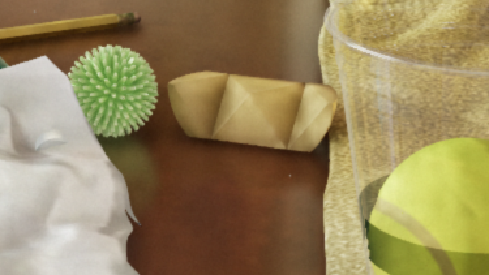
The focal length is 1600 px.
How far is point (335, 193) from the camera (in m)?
0.628
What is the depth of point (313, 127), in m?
0.687
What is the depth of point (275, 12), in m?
0.890
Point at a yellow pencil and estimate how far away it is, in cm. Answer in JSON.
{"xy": [84, 22], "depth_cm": 83.4}
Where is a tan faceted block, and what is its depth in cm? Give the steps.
Pixel: (202, 93)
Endpoints: (171, 102), (332, 119)
Size in pixels = sqrt((332 - 171)^2 + (119 - 102)^2) = 162 px
True size ≈ 7.2 cm
Distance from the camera = focal length * true size / size in pixels = 1600 * 7.2 / 162 = 71.1 cm
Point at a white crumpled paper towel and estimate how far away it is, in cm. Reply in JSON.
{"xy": [28, 231], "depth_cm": 58.0}
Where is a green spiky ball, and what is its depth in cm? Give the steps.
Pixel: (118, 73)
Endpoints: (99, 45), (131, 126)
Size in pixels = sqrt((131 - 99)^2 + (126 - 45)^2) = 87 px
True size ≈ 3.8 cm
Distance from the camera = focal length * true size / size in pixels = 1600 * 3.8 / 87 = 69.9 cm
